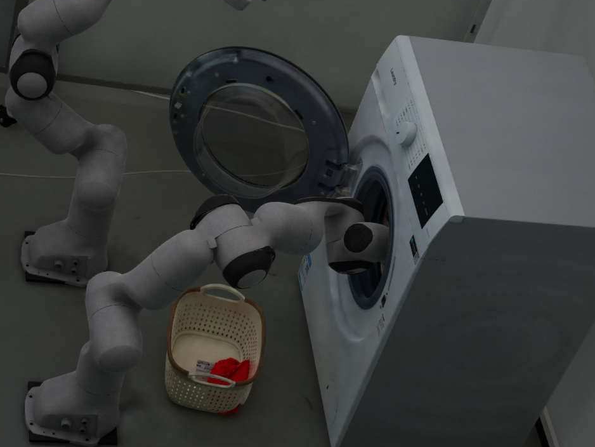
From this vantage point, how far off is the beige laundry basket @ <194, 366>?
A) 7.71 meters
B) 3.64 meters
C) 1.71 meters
B) 3.64 meters
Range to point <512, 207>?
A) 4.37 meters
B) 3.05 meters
B) 3.05 meters
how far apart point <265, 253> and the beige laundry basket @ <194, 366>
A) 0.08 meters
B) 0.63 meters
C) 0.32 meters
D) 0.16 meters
B) 0.63 meters
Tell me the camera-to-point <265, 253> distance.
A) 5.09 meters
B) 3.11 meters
B) 3.11 meters
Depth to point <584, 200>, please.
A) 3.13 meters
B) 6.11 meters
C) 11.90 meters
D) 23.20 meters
A) 3.13 meters
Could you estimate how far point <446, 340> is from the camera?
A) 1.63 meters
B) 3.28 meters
B) 3.28 meters
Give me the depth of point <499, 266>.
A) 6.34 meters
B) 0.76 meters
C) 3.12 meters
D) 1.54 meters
C) 3.12 meters
